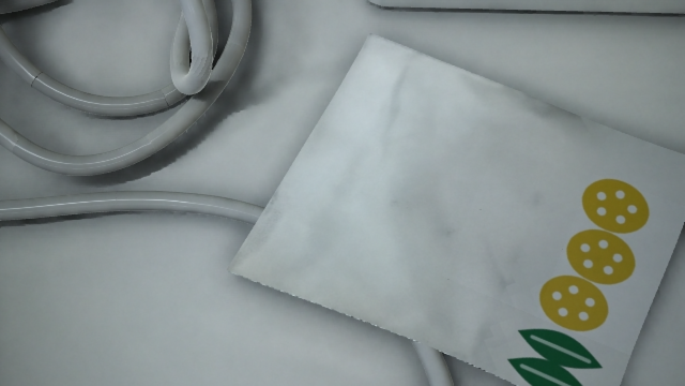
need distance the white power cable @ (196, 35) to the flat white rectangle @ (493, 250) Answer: 13.8 cm
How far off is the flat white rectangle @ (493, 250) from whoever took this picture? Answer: 40.0 cm
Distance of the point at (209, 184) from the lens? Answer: 43.9 cm
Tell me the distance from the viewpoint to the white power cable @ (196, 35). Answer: 38.8 cm
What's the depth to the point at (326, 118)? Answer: 43.7 cm
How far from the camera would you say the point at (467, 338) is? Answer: 38.8 cm
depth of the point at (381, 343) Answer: 40.0 cm
